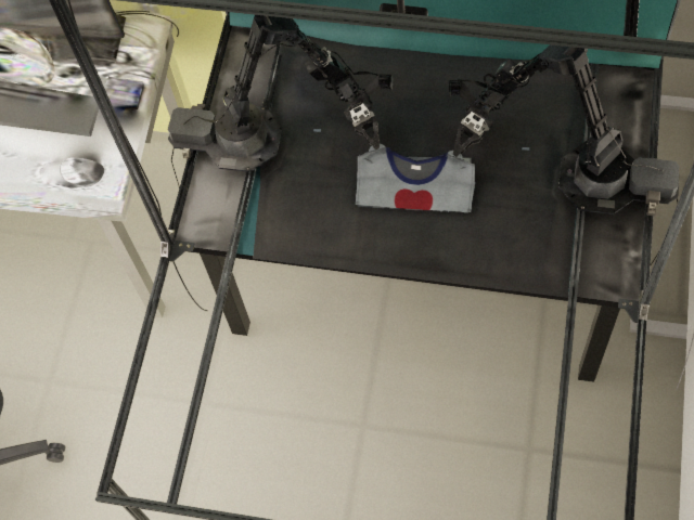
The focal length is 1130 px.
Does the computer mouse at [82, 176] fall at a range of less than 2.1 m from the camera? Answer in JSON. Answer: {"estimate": false}
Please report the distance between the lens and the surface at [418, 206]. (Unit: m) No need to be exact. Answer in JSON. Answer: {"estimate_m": 2.9}
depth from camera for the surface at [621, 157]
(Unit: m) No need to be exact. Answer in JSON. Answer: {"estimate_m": 2.8}
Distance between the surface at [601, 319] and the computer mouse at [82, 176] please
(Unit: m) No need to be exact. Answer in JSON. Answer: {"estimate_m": 1.4}
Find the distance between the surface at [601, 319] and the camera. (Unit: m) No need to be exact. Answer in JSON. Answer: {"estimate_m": 3.0}
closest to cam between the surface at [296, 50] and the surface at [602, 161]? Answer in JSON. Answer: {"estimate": "surface at [602, 161]"}
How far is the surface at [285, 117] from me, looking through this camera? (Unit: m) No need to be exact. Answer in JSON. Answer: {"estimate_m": 3.1}
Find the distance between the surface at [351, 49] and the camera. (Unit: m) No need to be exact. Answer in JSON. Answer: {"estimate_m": 3.2}
